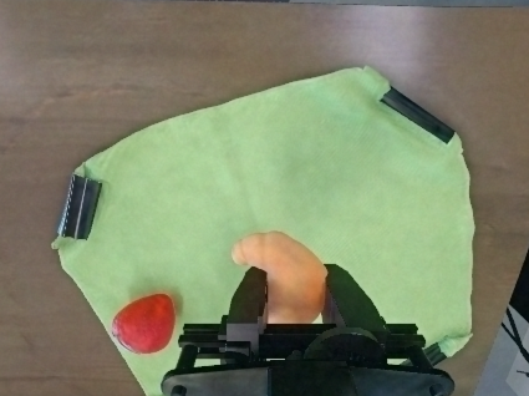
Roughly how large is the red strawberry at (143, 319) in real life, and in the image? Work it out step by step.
True size ≈ 4.0 cm
Edge pixels: (143, 296), (143, 353)
Apparent size = 353 - 296 = 57 px
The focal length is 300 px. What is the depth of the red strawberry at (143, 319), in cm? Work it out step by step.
Distance from the camera = focal length * true size / apparent size = 300 * 4.0 / 57 = 21.1 cm
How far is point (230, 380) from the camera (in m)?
0.10
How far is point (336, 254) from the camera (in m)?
0.23
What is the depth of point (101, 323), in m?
0.26
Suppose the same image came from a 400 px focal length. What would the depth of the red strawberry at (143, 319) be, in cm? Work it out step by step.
Distance from the camera = focal length * true size / apparent size = 400 * 4.0 / 57 = 28.1 cm
